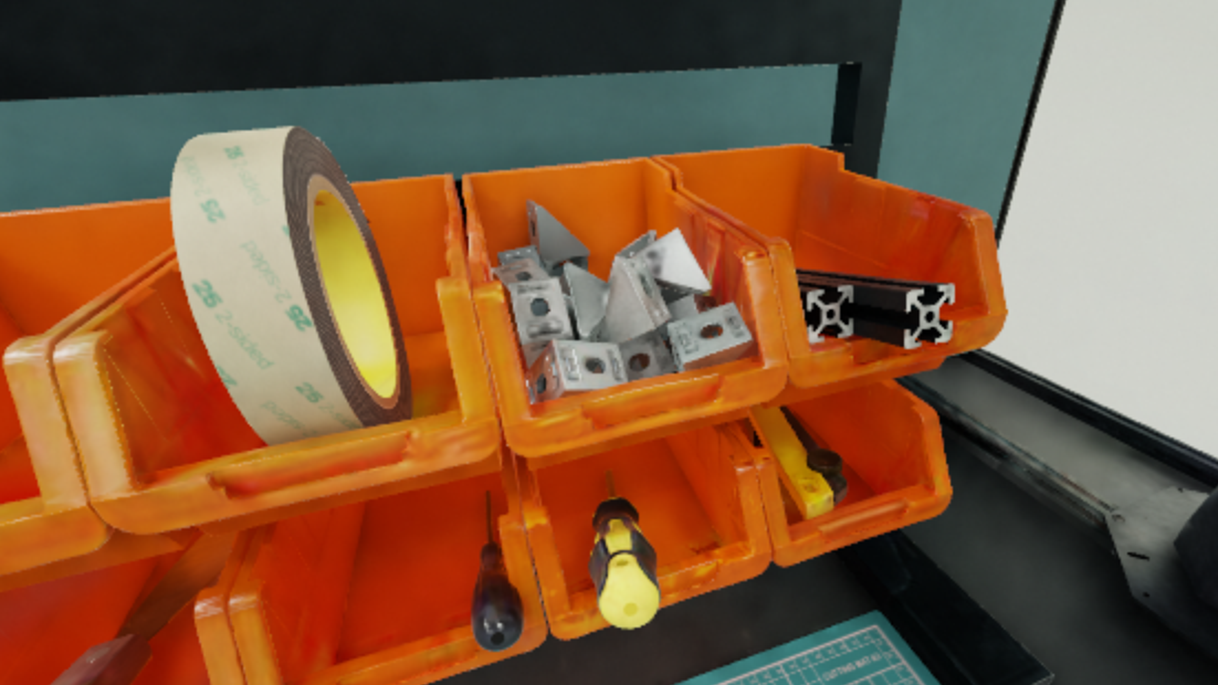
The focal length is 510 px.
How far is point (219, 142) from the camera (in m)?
0.148
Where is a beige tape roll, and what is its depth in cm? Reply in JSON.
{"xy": [244, 255], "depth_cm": 13.5}
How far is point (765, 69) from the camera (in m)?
0.465
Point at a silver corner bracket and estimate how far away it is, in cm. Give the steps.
Position in the image: (631, 283)
Edges: (612, 279), (637, 335)
Span in the image = sqrt((637 - 612)^2 + (335 - 279)^2) = 61 px
True span: about 2.3 cm
Distance from the camera = focal length * true span / span in the image = 510 * 2.3 / 61 = 19.2 cm
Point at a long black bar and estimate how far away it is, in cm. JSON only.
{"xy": [131, 51], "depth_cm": 21.3}
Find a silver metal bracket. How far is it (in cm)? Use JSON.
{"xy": [549, 365], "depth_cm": 18.1}
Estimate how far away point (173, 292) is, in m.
0.182
